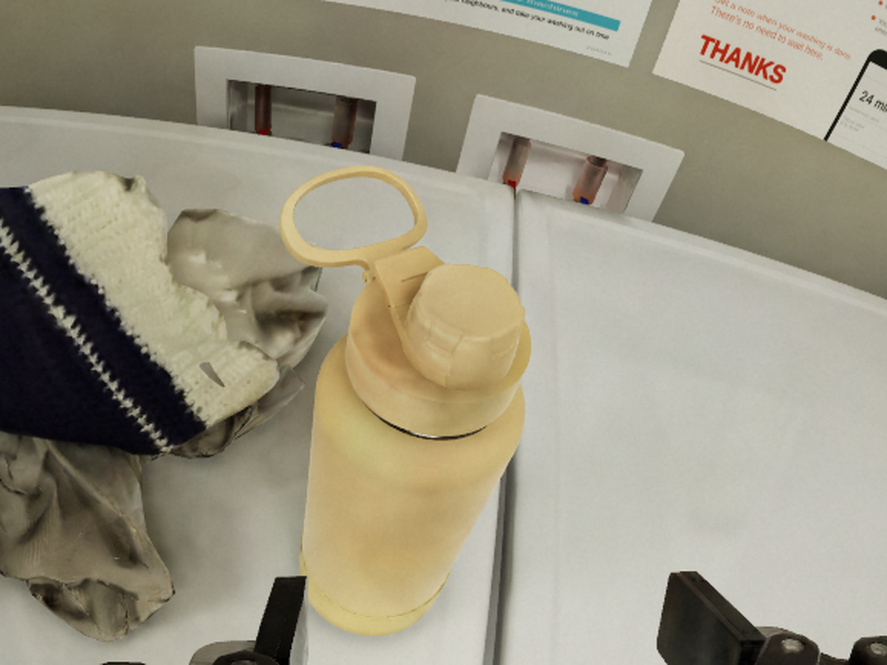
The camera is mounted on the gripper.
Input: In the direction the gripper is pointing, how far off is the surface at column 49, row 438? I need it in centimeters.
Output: 24.2
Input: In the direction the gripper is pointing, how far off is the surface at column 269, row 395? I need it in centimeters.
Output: 30.4
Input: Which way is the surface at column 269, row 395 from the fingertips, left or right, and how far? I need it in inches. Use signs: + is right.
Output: -3.7
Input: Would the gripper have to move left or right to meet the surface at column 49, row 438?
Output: left
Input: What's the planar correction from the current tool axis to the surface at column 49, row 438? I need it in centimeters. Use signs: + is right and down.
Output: (-22.6, 2.0)
